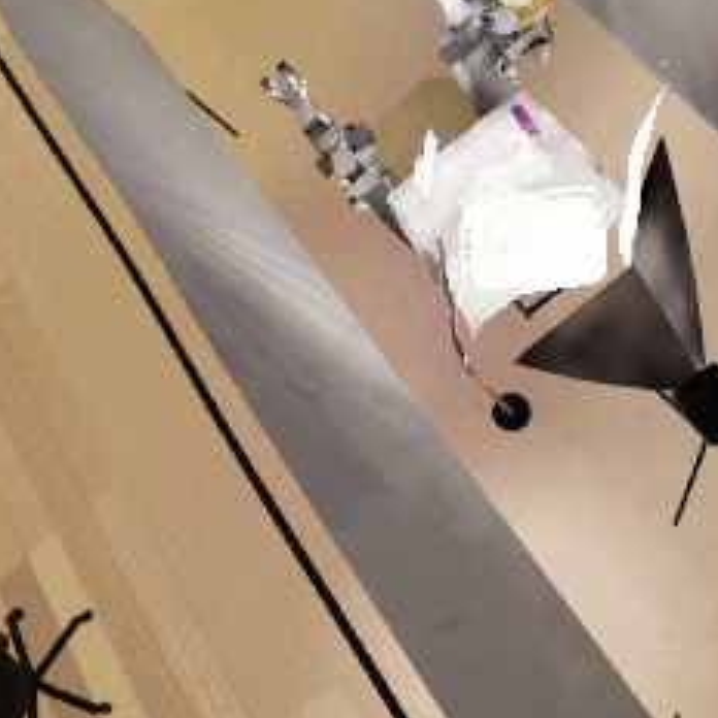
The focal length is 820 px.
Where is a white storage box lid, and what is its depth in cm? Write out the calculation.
Pixel: (530, 233)
Endpoints: (526, 195), (539, 290)
Span in pixels = √((539 - 526)² + (290 - 195)²) = 96 px
Physical span ≈ 27.7 cm
Depth = focal length · physical span / span in pixels = 820 · 27.7 / 96 = 236.6 cm
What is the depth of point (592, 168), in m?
2.261
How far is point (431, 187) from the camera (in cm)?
242.0
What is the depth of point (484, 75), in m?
2.540
